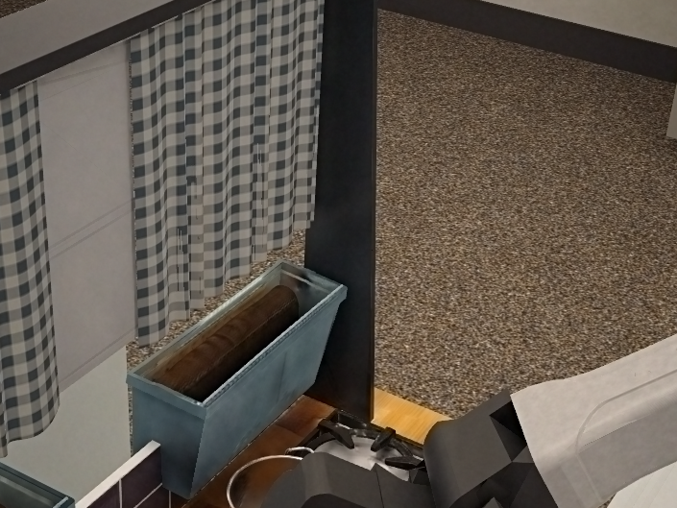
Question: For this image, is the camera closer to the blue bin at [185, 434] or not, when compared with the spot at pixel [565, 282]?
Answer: yes

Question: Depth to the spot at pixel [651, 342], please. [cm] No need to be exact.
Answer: ~238 cm

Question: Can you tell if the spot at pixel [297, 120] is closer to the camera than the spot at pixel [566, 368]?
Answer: yes

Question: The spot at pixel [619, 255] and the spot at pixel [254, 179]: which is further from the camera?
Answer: the spot at pixel [619, 255]

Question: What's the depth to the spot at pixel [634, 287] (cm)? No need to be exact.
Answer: ~255 cm

